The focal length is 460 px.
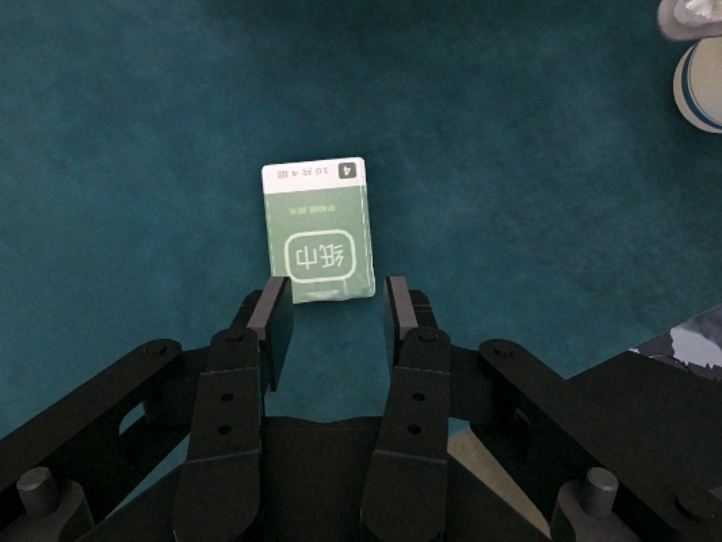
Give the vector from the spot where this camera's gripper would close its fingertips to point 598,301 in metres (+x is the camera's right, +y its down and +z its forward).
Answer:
(0.139, 0.004, 0.095)

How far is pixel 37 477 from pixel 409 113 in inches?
8.97

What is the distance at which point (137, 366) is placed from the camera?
4.22 inches

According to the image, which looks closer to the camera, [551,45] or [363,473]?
[363,473]

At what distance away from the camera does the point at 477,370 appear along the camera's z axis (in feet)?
0.377

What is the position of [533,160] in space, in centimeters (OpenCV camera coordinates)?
(9.4, -6.1, 25.1)

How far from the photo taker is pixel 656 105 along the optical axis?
24.9 centimetres

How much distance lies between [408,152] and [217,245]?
0.119 m

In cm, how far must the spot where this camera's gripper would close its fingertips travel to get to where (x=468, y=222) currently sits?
12.3

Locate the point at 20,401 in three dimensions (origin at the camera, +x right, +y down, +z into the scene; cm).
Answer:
(-19.6, 7.5, 26.1)

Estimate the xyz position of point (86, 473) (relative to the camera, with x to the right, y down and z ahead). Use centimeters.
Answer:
(-5.5, 4.1, 9.1)

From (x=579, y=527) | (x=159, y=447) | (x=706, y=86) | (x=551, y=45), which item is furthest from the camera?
(x=551, y=45)

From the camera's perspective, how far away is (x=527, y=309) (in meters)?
0.255

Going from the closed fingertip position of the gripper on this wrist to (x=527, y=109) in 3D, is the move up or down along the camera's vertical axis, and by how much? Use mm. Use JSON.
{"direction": "up", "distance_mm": 102}

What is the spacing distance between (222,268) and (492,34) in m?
0.197

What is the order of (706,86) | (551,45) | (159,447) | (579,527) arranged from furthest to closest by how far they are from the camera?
(551,45) > (706,86) > (159,447) > (579,527)

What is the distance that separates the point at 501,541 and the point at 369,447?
27 mm

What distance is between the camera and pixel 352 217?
9.11 inches

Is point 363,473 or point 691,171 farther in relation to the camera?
point 691,171

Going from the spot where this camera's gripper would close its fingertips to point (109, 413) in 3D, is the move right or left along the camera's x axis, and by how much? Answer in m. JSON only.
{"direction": "left", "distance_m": 0.044}

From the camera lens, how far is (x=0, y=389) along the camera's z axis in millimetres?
261

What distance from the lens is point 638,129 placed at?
0.250m

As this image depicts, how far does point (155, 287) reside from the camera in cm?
25.7

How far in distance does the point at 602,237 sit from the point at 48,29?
32.9cm

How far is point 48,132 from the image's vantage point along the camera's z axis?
10.04 inches

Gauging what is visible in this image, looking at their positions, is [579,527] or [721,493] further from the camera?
[721,493]

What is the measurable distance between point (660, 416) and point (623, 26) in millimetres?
272
